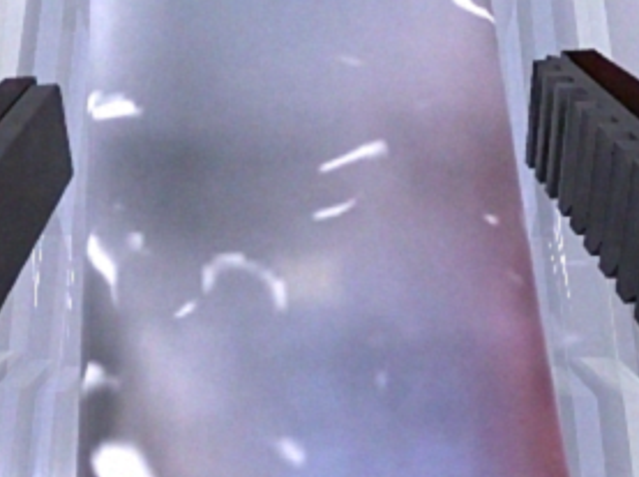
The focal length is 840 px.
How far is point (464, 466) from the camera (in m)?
0.096
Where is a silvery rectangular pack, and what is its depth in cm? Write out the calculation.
Position in the image: (312, 49)
Opposite edges: (83, 223), (525, 223)
Span in pixels = 525 - 83 = 442 px
Real span ≈ 5.8 cm
Distance from the camera = focal length · real span / span in pixels = 840 · 5.8 / 442 = 11.0 cm
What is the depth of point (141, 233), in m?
0.108
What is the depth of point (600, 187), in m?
0.073
